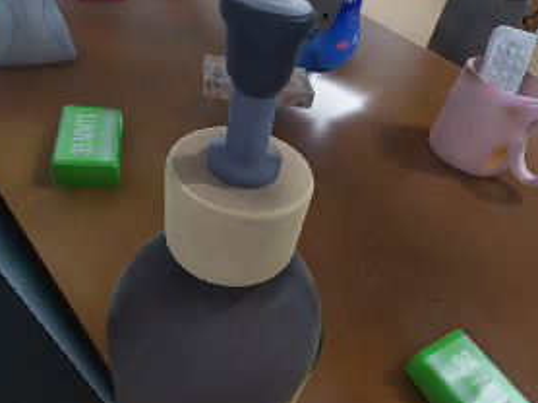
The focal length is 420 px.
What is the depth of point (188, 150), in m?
0.102
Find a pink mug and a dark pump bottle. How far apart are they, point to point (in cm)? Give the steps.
Pink mug: pixel (504, 121), depth ≈ 42.4 cm
Dark pump bottle: pixel (198, 359), depth ≈ 11.3 cm
Gap in the image plane ≈ 29.0 cm
Depth gap = 42.4 - 11.3 = 31.1 cm
Distance = √(gap in the image plane² + depth gap²) = √(29.0² + 31.1²) = 42.5 cm
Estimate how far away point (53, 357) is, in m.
0.141
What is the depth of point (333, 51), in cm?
55.2
